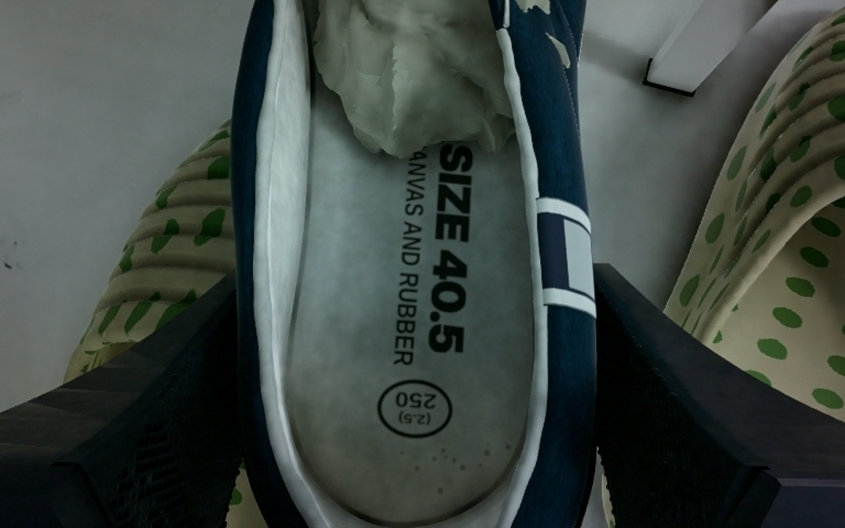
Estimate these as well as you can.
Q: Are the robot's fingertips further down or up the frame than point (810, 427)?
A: up
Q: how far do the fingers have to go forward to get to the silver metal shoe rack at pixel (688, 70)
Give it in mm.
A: around 125 millimeters
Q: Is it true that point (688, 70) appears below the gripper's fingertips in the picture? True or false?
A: false
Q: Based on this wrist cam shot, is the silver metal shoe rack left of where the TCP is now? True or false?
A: false
